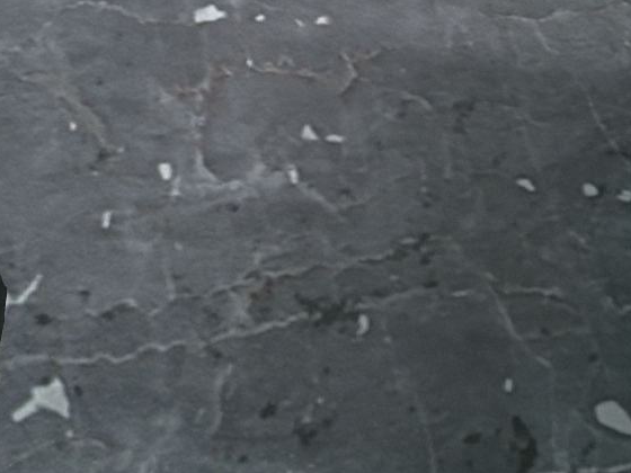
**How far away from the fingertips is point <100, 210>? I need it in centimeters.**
11.4 centimeters

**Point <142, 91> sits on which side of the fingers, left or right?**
left

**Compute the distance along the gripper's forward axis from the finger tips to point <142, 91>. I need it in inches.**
3.8 inches

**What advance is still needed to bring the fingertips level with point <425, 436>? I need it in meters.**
0.029 meters

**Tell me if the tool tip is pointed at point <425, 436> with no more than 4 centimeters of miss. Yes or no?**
no

